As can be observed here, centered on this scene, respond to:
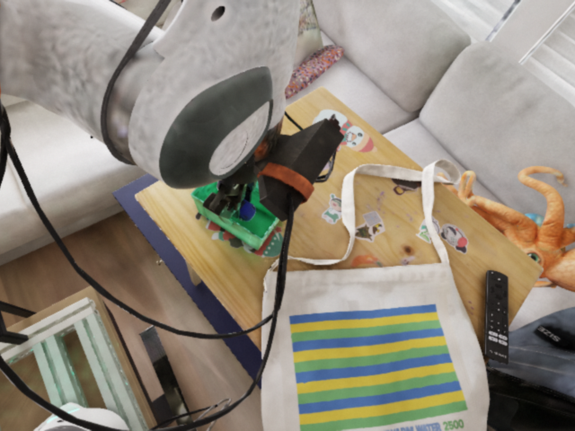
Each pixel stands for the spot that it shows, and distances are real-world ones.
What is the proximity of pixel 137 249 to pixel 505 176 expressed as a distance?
1641 mm

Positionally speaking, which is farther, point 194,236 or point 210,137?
point 194,236

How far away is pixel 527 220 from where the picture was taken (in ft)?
3.584

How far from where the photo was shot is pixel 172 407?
1086 mm

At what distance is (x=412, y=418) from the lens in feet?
1.476

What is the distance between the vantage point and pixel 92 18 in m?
0.195

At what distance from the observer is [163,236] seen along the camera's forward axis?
105.9cm

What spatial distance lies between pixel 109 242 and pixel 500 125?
5.769ft

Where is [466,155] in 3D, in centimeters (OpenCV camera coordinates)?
(78.0, -26.1, 137.4)

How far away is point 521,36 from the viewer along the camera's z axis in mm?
1240

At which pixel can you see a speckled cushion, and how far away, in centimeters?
[331, 57], 155.8 centimeters

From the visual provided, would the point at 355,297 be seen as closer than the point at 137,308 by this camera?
Yes

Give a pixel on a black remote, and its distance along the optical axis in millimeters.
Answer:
(492, 329), 521 millimeters

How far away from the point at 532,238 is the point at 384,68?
3.187ft

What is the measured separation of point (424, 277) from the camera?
1.771 ft

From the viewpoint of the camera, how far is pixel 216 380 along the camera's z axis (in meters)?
1.257

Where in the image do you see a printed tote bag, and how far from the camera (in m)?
(416,331), 0.510 m

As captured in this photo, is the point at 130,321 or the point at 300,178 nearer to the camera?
the point at 300,178

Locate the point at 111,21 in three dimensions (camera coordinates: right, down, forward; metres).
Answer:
(-0.114, -0.126, 0.197)

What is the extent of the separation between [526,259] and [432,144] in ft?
3.192
